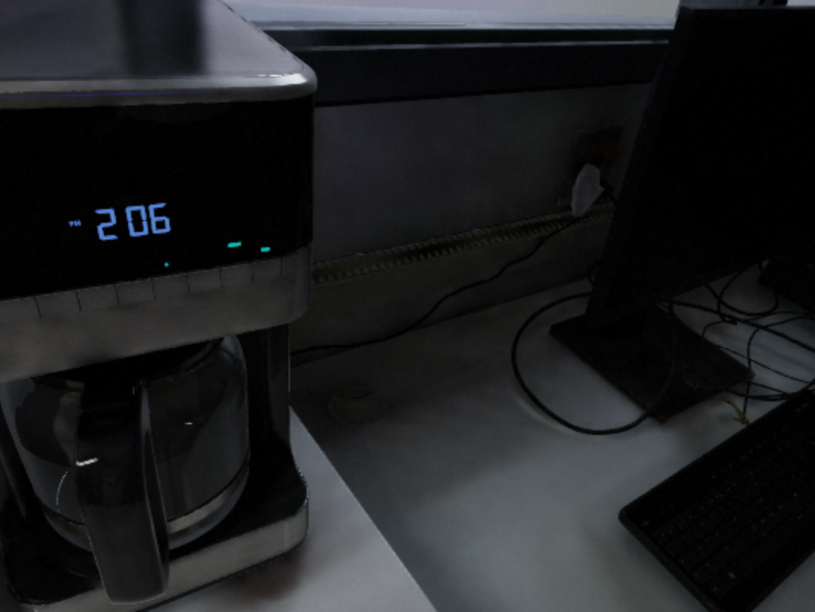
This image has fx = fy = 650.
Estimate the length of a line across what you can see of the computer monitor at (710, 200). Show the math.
True size ~ 52.0 cm
Edges: (614, 389), (811, 6)
Size in the image = sqrt((811 - 614)**2 + (389 - 6)**2) = 431 px
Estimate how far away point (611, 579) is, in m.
0.69
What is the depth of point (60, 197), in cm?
27.0
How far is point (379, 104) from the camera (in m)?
0.76
